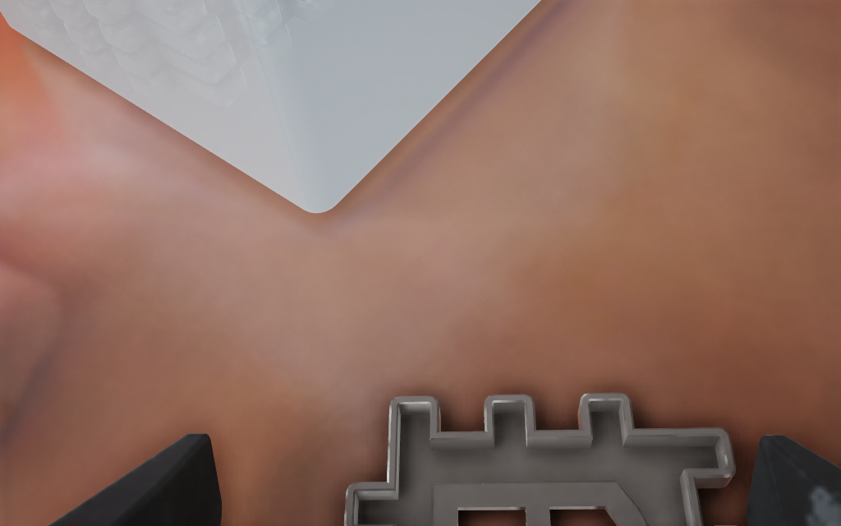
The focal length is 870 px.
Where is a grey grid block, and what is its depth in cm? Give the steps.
Location: (649, 481)
Opposite edges: (387, 459), (734, 459)
Size in pixels = 734 - 387 = 347 px
True size: about 4.9 cm
Depth = focal length * true size / size in pixels = 870 * 4.9 / 347 = 12.3 cm
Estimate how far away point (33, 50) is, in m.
0.188
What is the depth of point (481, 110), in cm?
16.9
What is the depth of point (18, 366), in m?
0.145
